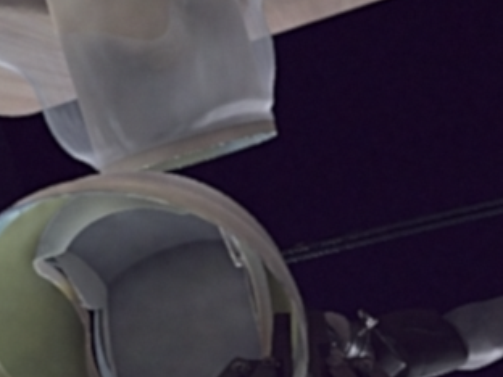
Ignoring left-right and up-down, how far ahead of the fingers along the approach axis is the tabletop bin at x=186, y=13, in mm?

116 millimetres or so.

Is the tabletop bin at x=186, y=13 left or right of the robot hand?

Left.

